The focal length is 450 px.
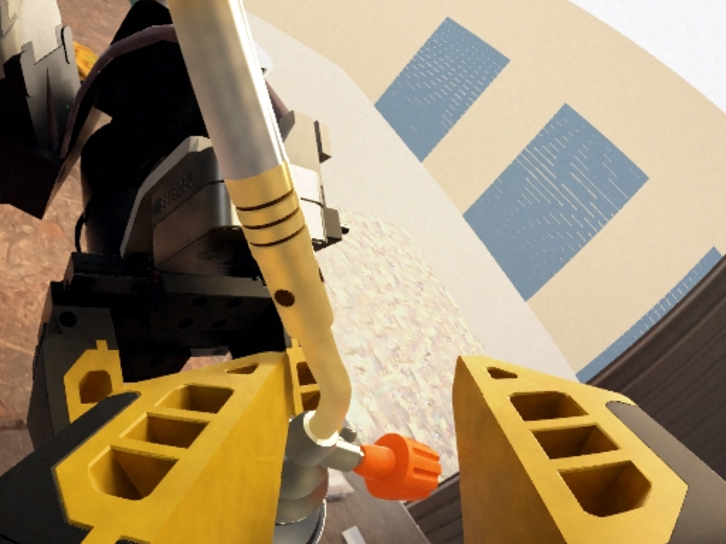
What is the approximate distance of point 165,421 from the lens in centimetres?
6.3

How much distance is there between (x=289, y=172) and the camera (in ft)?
0.245

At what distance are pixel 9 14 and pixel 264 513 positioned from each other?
0.673ft

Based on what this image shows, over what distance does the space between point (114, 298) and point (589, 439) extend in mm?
165

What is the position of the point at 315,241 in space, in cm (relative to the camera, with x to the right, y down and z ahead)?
(-1.3, -0.9, 12.6)

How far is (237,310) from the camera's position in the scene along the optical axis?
0.178m

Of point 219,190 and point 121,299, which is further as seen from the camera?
point 121,299

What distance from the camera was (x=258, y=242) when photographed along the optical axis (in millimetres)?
77

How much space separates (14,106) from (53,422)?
0.139 metres

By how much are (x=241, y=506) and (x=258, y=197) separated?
0.168 ft

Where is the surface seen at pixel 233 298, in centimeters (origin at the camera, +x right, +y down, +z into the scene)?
(-5.1, 1.1, 17.0)

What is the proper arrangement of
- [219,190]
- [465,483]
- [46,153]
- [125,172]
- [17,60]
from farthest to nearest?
1. [125,172]
2. [46,153]
3. [17,60]
4. [219,190]
5. [465,483]

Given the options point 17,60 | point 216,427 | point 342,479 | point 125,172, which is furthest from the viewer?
point 342,479

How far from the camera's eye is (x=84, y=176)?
196 mm

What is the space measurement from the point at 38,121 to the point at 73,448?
0.178 m

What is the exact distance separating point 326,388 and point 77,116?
16.6cm

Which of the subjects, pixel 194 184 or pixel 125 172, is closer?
pixel 194 184

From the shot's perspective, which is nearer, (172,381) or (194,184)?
(172,381)

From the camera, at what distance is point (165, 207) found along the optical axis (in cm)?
11.8

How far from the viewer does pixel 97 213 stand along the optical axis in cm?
17.7

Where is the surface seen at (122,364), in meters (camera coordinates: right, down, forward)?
(-0.102, 0.041, 0.169)

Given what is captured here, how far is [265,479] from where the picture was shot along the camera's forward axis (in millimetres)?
78

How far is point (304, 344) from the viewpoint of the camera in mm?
93
